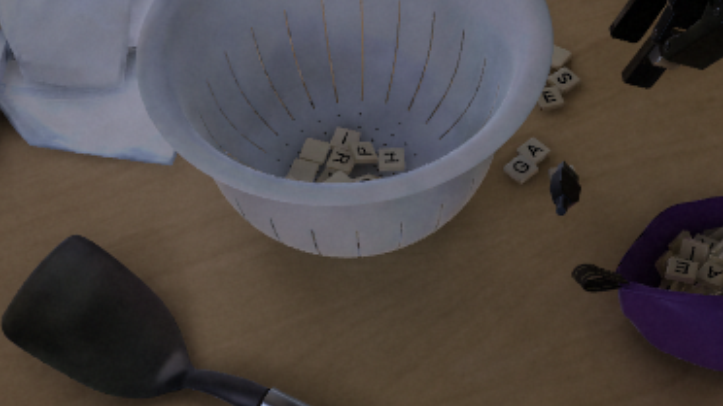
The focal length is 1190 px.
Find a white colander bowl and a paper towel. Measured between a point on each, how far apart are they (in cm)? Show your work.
White colander bowl: at (216, 0), depth ≈ 82.5 cm
Paper towel: at (70, 39), depth ≈ 97.4 cm
Offset across the image ≈ 13.3 cm
Depth offset = 97.4 - 82.5 = 14.9 cm
Total distance = √(offset across the image² + depth offset²) = √(13.3² + 14.9²) = 20.0 cm
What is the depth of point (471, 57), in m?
0.854
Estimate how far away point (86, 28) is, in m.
0.977
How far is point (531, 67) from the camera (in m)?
0.737
